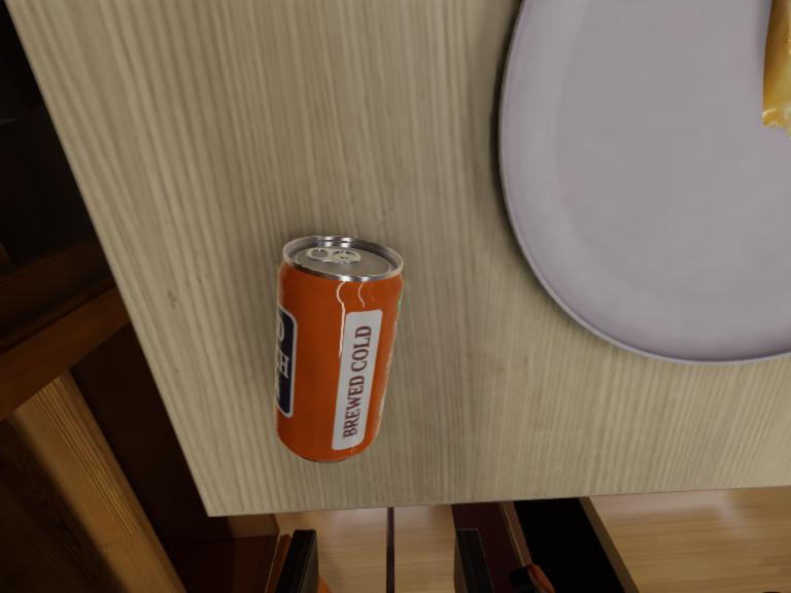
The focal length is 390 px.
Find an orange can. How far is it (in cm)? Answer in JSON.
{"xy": [315, 297], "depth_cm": 15.7}
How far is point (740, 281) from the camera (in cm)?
21.4
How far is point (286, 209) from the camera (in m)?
0.199
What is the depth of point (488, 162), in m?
0.191
